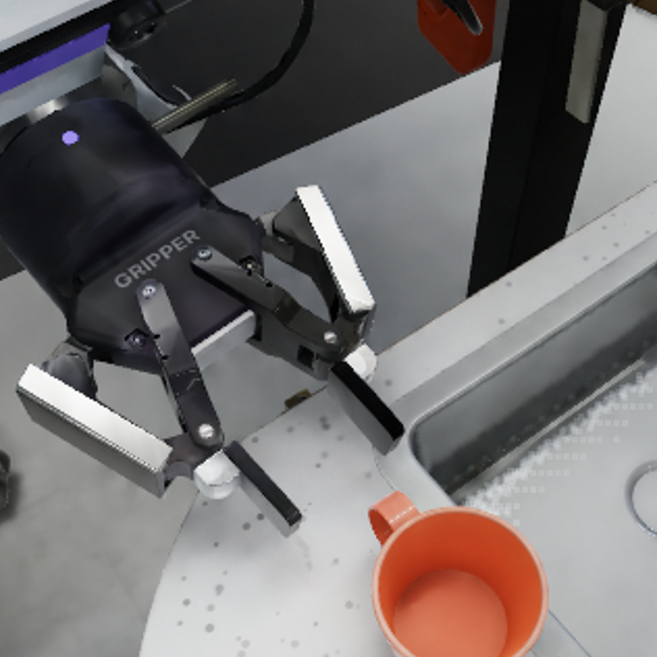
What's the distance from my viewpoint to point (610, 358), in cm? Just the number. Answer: 45.2
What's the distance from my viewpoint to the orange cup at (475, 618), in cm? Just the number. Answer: 31.4
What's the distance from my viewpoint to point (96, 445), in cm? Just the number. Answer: 31.2
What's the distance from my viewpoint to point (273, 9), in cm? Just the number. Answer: 147.7
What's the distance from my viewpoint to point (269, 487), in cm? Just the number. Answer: 30.9
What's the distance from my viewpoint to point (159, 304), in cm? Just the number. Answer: 32.8
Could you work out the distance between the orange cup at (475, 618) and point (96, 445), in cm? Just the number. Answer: 14.8
